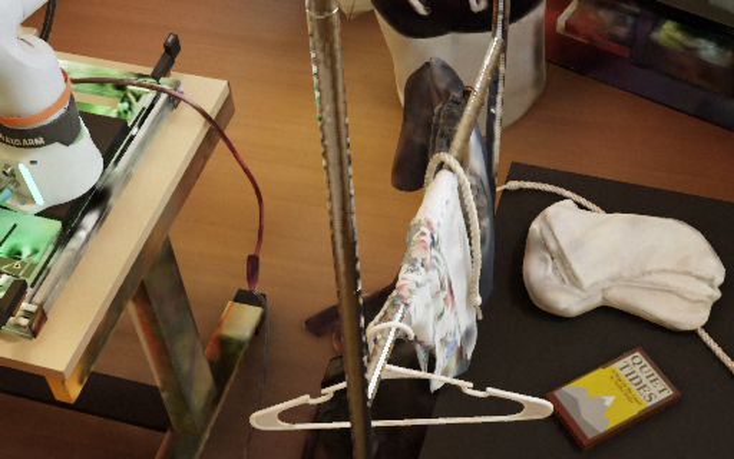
Query: In this image, which is closer: the yellow book seen at (x=608, y=390) or the white floral cloth seen at (x=439, y=258)?
Result: The white floral cloth
Query: Is the cream rope seen at (x=430, y=174) at a shallower depth than the clothes rack seen at (x=339, y=155)? (Y/N)
Result: N
Query: What distance is the white hanger seen at (x=532, y=409) from the camera at? Don't use digits.
Result: Five feet
